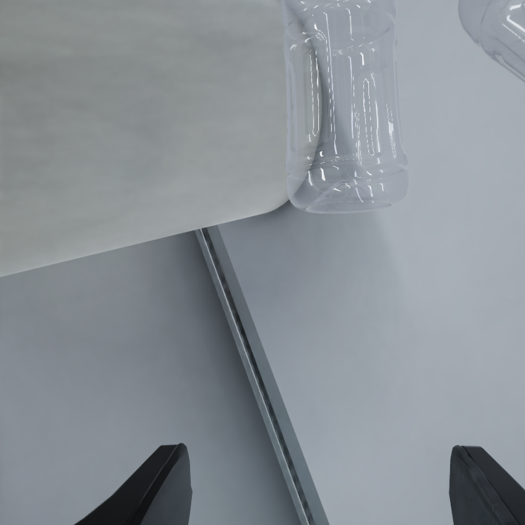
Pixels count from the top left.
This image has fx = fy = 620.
How much approach distance remains between the fingertips and the clear plastic bottle at <368, 170>?
=> 0.166 m
How far does the clear plastic bottle at <368, 170> sit to either side of the jaws?
=> 0.023 m to the right
sideways + vertical offset from gripper axis to the spot at pixel <104, 5>
=> 0.101 m to the left, 0.155 m up
